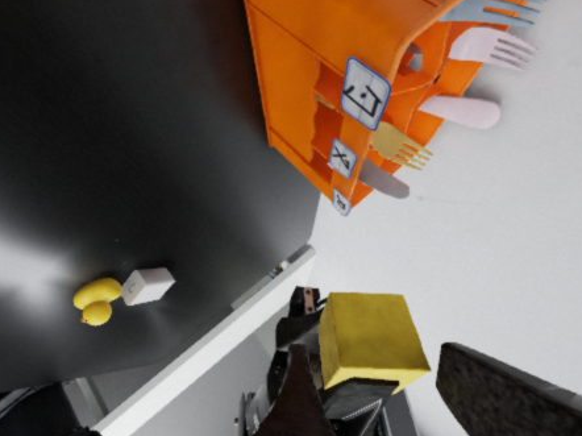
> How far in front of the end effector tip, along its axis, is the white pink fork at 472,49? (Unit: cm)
13.8
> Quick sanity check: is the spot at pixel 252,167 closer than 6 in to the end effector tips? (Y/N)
N
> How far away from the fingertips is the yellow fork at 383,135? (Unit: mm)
208
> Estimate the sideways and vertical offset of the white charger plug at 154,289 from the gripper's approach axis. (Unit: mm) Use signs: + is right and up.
(-187, -61)
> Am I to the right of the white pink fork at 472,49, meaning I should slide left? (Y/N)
N
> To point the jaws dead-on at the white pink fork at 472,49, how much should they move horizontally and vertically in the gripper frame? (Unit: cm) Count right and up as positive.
(11.6, 17.3)
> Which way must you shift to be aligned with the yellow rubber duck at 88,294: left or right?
left
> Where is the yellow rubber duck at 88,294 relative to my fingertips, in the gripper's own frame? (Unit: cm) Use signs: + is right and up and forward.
(-23.7, -4.5, 19.1)
